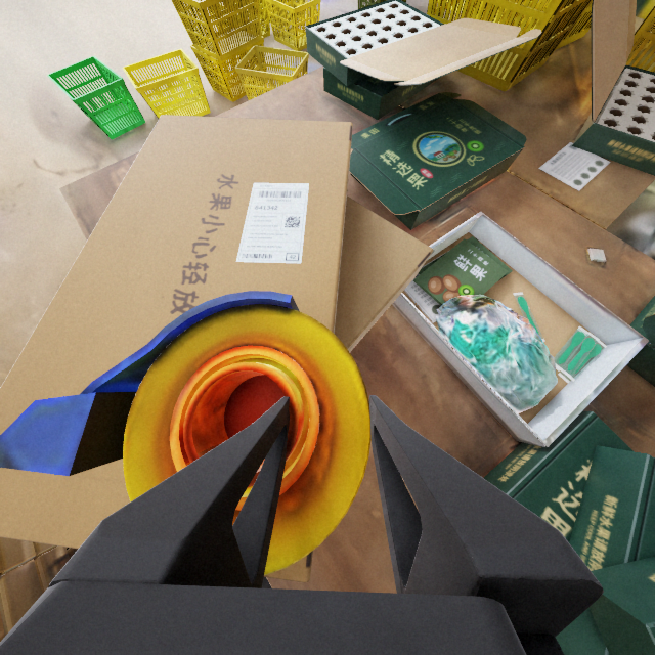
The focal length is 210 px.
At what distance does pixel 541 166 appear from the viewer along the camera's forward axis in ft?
2.325

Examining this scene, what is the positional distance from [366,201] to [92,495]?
0.811 meters

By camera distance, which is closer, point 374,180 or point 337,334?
point 337,334

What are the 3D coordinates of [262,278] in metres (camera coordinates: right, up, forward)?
(-0.073, 0.054, 0.233)

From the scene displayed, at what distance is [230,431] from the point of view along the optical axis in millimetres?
130

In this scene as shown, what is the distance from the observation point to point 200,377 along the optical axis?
4.50 inches

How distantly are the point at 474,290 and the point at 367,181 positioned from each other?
42.6cm

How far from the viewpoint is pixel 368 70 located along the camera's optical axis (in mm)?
645

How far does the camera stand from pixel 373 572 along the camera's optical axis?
0.376 meters

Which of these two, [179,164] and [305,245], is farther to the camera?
[179,164]

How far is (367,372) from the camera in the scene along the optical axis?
49.5cm

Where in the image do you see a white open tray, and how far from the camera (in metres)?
(554, 308), 0.535 metres

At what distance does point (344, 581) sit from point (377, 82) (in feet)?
4.754

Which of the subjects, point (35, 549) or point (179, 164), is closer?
point (179, 164)

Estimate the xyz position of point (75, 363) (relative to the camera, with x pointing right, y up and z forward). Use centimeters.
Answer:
(-24.9, -3.6, 20.5)

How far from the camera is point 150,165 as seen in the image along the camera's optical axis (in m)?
0.299

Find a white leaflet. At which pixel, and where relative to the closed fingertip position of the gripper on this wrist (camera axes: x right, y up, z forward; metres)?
[581, 170], offset (0.852, 0.569, 0.586)

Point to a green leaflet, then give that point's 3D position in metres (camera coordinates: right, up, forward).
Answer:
[439,277], at (0.294, 0.130, 0.545)

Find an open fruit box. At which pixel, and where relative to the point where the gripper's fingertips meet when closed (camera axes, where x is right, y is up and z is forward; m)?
(406, 35), offset (0.293, 1.128, 0.661)

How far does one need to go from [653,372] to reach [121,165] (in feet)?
5.410

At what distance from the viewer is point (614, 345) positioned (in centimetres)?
48.2

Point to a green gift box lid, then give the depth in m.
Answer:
[456, 148], 0.642 m
